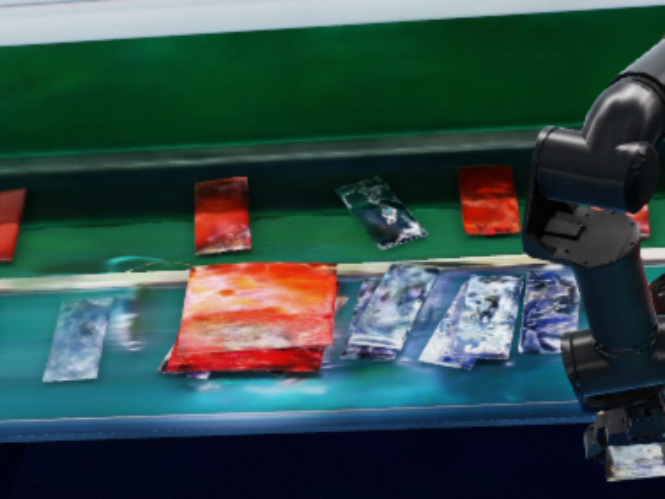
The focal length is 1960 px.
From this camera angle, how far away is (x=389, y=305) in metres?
2.843

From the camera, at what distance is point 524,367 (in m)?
2.713

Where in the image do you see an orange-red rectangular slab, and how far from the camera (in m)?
(252,310), 2.860 m

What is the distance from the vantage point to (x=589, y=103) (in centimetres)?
317.9

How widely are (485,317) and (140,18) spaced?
64.3 centimetres

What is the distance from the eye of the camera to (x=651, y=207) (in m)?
2.993

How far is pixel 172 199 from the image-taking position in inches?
125.11

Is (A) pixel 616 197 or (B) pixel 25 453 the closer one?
(A) pixel 616 197

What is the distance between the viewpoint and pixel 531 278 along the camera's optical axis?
2863 mm

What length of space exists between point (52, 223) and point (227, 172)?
0.298 meters

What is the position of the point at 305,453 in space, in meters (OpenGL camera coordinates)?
(-0.052, -0.389, -3.724)

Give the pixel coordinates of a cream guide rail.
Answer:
(98, 280)

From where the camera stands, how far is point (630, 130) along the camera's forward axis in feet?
6.681

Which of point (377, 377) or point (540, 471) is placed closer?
point (377, 377)

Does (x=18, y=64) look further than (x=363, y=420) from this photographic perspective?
Yes

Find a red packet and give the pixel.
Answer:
(223, 223)

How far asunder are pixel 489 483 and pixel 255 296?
0.887m

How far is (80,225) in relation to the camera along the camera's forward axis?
314.7 cm

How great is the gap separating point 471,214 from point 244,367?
466mm

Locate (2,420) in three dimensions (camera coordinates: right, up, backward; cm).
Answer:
(-46.4, -24.0, -275.8)
